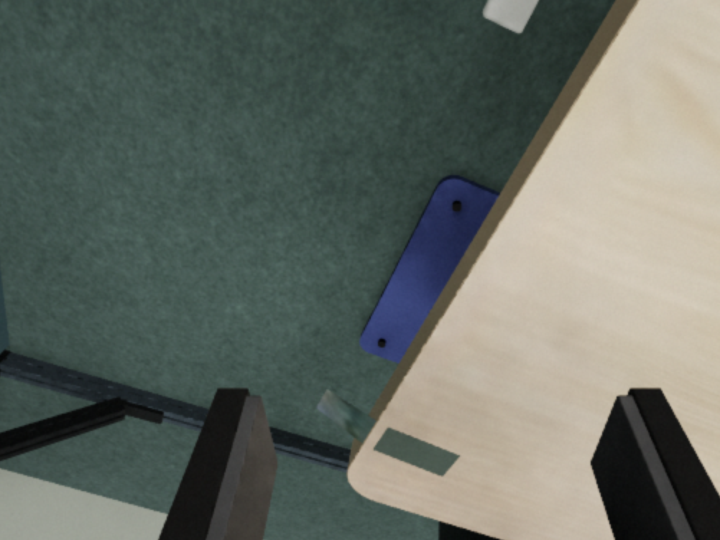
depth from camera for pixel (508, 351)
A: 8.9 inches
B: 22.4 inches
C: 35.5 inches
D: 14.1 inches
A
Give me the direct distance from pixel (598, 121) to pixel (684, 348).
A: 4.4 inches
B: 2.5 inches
A
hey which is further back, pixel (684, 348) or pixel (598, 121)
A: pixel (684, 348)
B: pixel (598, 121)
A
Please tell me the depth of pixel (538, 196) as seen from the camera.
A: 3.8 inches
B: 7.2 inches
B
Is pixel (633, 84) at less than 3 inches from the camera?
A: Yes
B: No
B
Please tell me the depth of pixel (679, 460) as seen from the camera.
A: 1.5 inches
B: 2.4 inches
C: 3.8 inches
C
